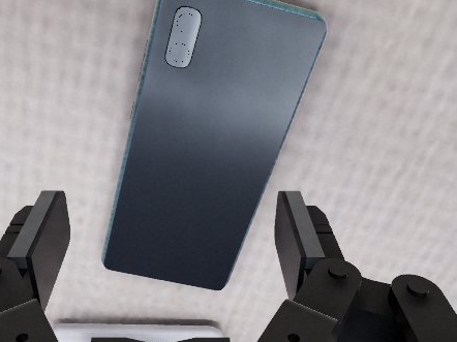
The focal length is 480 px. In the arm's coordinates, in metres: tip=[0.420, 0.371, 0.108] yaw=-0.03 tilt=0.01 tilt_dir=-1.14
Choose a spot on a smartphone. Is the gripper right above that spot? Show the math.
Smartphone: at (210, 91)
Spot straight below the gripper: (176, 128)
Gap right in the picture ≈ 0.015 m
Gap up in the picture ≈ 0.018 m
Picture right, in the arm's axes = (cos(yaw), sin(yaw)) = (cos(-0.03), sin(-0.03)) = (1.000, -0.030)
Picture up, in the arm's axes = (-sin(yaw), cos(yaw)) = (0.030, 1.000)
Move = gap right × picture right + gap up × picture up = 0.015 × (1.000, -0.030) + 0.018 × (0.030, 1.000) = (0.016, 0.018) m
Goal = tip + move = (0.420, 0.371) + (0.016, 0.018) = (0.436, 0.389) m
Distance to move = √(0.016² + 0.018²) = 0.024 m
Lined up (within 0.02 m)? 0.024 ≥ 0.02, so no
